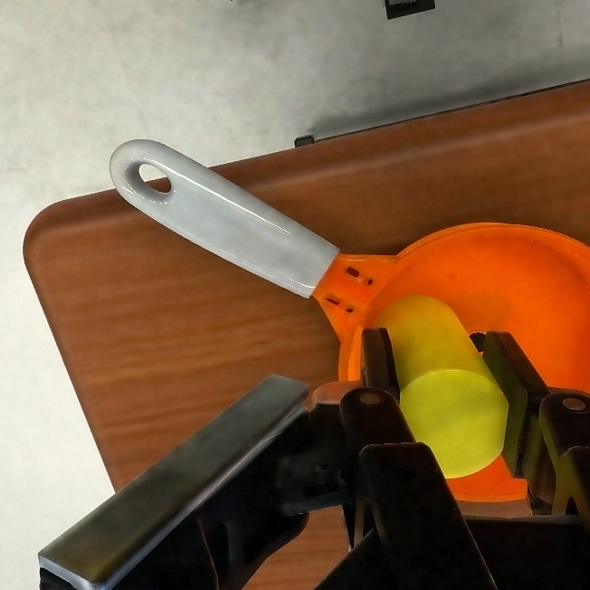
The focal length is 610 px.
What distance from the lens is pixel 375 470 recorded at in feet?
0.315

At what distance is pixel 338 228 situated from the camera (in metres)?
0.197

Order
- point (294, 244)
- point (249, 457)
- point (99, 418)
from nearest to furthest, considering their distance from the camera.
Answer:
point (249, 457) → point (294, 244) → point (99, 418)

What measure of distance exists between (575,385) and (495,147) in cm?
8.4

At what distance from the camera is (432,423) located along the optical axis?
14.5 centimetres

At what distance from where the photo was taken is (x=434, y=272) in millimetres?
196

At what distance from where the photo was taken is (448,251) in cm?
19.3

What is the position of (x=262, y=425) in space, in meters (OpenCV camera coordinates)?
(-0.006, 0.023, 0.108)

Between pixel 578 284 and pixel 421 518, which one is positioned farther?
pixel 578 284

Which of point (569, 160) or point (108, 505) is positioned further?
point (569, 160)

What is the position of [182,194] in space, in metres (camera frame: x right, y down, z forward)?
(-0.029, -0.026, 0.158)

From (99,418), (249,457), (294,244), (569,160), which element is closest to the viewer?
(249,457)

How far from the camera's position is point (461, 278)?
0.195 m

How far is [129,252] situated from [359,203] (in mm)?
78

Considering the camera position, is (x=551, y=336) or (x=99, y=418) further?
(x=99, y=418)

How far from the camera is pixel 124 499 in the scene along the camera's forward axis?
0.293 ft

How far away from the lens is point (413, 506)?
0.088 metres

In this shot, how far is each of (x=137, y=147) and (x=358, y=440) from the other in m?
0.093

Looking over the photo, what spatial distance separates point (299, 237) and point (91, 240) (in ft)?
0.263

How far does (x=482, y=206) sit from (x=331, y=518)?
0.132 meters

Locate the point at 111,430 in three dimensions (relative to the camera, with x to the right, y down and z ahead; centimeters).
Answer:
(-6.9, 5.1, 23.0)

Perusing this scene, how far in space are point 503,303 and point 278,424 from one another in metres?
0.111

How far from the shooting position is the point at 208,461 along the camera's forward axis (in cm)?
9.8
